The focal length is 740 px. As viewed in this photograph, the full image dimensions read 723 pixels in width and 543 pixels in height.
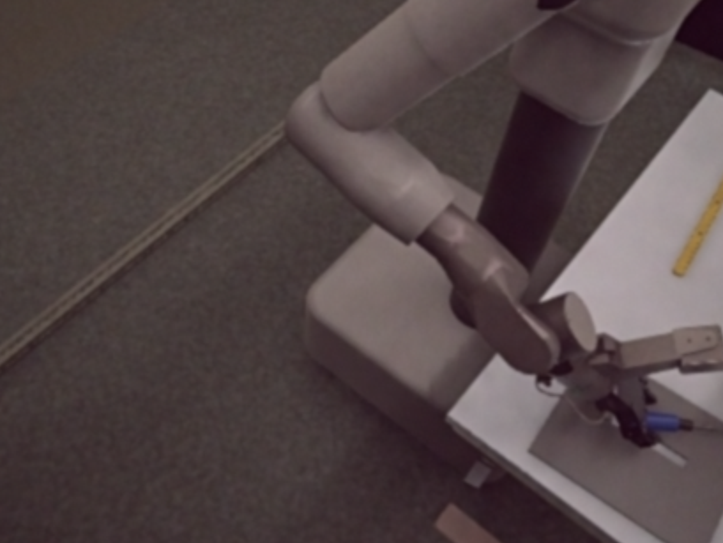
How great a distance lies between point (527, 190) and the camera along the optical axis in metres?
1.110

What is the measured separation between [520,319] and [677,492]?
36.9 centimetres

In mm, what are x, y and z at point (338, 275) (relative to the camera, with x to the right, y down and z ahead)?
(-47, 7, 1514)

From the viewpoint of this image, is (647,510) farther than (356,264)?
No

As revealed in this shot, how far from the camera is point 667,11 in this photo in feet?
2.437

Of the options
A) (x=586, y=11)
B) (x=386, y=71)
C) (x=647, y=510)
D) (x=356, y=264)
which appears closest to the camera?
(x=386, y=71)

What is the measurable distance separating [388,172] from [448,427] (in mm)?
766

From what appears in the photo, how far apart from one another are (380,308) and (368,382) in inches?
6.24

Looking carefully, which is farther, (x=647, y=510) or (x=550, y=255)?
(x=550, y=255)

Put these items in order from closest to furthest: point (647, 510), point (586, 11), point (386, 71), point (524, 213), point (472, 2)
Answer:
point (472, 2), point (386, 71), point (586, 11), point (647, 510), point (524, 213)

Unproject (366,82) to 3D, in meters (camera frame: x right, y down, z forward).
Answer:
(0.005, -0.182, 0.721)

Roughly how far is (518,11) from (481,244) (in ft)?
0.782

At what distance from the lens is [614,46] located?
0.833m

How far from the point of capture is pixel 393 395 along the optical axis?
147.2cm

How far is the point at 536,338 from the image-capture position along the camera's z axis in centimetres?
74.2

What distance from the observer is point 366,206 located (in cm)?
78.0

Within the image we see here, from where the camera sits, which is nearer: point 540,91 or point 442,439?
point 540,91

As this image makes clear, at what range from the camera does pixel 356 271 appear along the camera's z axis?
1521 mm

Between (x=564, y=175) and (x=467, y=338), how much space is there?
1.547ft

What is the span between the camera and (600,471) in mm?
931

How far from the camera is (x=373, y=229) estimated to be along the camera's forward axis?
1.584 m

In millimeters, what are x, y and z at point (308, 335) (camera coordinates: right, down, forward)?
(-112, 134, 1566)

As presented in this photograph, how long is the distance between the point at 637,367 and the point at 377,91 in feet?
1.325
